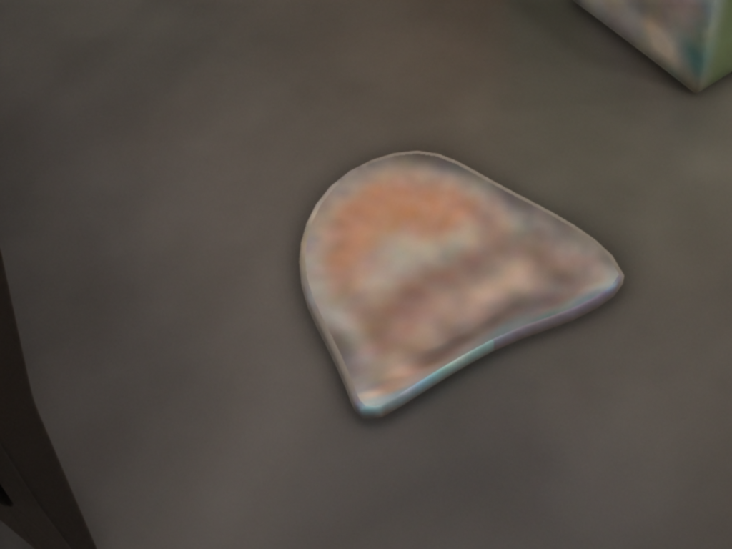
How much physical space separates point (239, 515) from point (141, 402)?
0.035m

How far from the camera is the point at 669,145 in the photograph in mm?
288

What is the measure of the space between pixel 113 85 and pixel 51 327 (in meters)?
0.077

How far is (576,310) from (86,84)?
0.467 ft

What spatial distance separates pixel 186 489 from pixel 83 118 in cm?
11.3

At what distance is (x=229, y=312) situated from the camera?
265mm

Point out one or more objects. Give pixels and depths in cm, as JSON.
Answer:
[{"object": "flat fan-shaped trinket", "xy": [404, 300], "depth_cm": 25.9}]

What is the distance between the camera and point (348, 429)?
24.4 cm

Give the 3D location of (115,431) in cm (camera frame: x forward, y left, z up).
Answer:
(24.7, 5.1, -3.2)

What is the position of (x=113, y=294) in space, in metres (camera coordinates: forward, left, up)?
(0.270, 0.056, -0.004)

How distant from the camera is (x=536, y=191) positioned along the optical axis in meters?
0.281

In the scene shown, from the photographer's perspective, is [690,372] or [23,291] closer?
[690,372]

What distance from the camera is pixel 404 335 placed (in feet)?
0.829

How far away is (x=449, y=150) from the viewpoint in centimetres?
29.2

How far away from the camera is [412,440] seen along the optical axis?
0.792 feet

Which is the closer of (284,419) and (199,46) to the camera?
(284,419)

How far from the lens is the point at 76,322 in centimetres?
26.6
